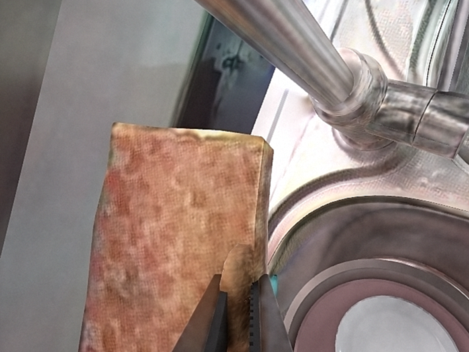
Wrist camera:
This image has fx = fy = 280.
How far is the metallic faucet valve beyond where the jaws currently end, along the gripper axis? Roughly 1.2 inches ahead of the tips.
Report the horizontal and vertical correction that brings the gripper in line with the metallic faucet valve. Move the gripper 4.1 inches to the right and 3.2 inches up.
